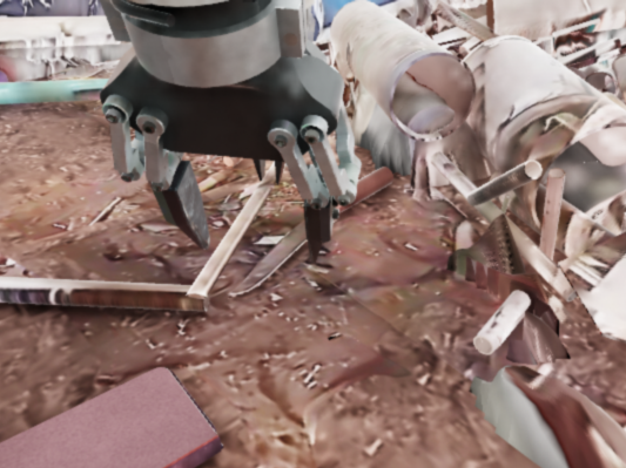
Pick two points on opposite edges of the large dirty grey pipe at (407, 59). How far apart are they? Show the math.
Real size ≈ 9.1 cm
Edges: (371, 96), (429, 38)
Size in pixels = √((429 - 371)² + (96 - 38)²) = 82 px
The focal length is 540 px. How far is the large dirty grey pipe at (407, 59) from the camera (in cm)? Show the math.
Depth = focal length · real size / size in pixels = 540 · 9.1 / 82 = 59.9 cm
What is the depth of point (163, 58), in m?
0.17
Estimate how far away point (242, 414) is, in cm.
38.1
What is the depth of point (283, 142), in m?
0.20
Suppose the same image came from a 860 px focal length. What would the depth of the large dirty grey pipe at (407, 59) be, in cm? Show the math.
Depth = focal length · real size / size in pixels = 860 · 9.1 / 82 = 95.4 cm
